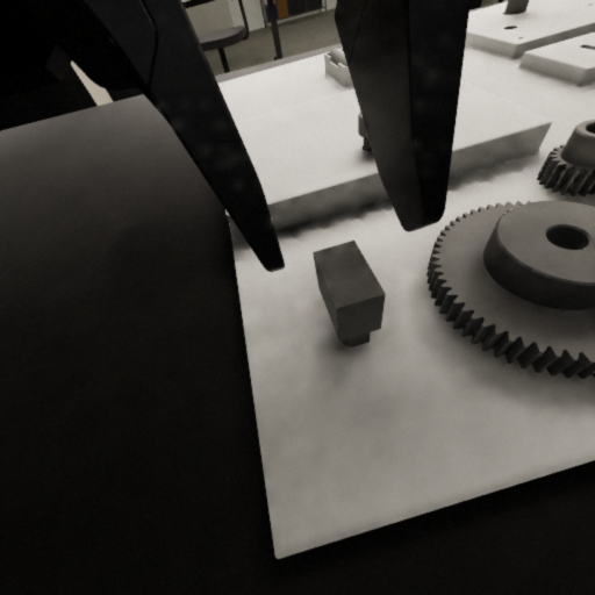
Prompt: Camera-to-large grey gear at (487,284) range (inches)? Number only.
Response: 3.2

Prompt: Camera-to-grey rectangular block at (346,264) range (inches)? Number only.
Response: 2.9

Prompt: Camera-to-spot at (77,230) range (inches)? Number only.
Response: 6.8

Prompt: Camera-to-spot at (203,414) range (inches)? Number only.
Response: 3.5

Prompt: Camera-to-spot at (521,449) range (inches)? Number only.
Response: 2.6

Prompt: Camera-to-spot at (227,264) range (inches)? Number only.
Response: 5.2

Prompt: How far is the spot at (553,209) from where the picture was taken (inches)? Number only.
Response: 3.2

Prompt: From this vantage point, how far off is the spot at (165,570) (inches)? Number only.
Response: 2.7

